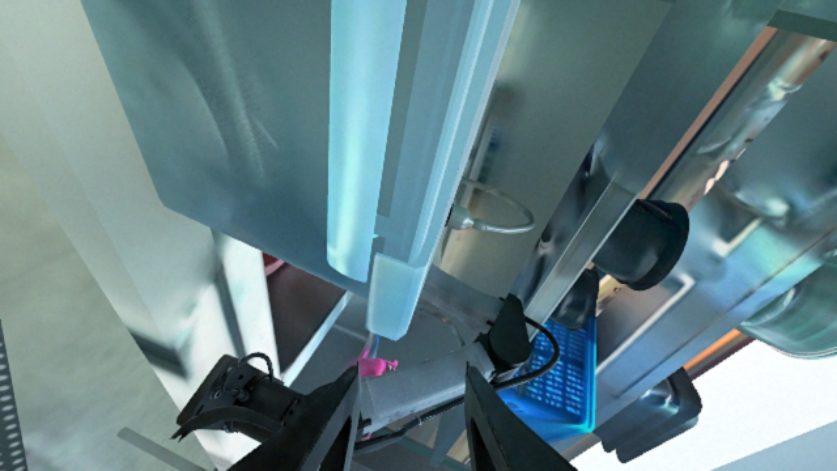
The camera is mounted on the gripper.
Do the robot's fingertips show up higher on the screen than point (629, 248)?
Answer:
no
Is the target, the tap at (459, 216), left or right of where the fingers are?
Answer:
right
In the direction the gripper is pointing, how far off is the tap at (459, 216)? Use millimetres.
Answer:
402
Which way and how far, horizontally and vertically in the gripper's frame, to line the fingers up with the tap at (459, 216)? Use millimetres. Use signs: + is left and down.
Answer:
(-72, 45)
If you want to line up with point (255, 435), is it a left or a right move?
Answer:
left
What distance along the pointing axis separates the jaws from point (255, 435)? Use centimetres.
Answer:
15.7
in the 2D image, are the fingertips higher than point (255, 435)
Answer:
yes
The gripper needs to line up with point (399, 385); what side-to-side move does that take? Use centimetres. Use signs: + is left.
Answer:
2.3
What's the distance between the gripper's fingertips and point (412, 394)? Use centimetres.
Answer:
31.5
